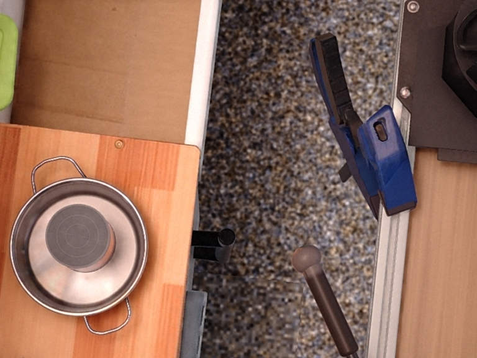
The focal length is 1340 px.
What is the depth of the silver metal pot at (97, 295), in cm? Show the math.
Real span ≈ 9.9 cm
Edges: (56, 313), (103, 181)
Span in pixels = sqrt((103 - 56)^2 + (313 - 181)^2) = 140 px
Depth = focal length * real span / span in pixels = 1340 * 9.9 / 140 = 94.8 cm
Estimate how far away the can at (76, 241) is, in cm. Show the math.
Real span ≈ 4.4 cm
Edges: (57, 261), (102, 216)
Span in pixels = sqrt((102 - 57)^2 + (261 - 216)^2) = 64 px
Depth = focal length * real span / span in pixels = 1340 * 4.4 / 64 = 92.1 cm
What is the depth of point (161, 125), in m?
1.096
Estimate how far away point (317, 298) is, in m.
0.904
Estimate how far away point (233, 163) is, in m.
1.527
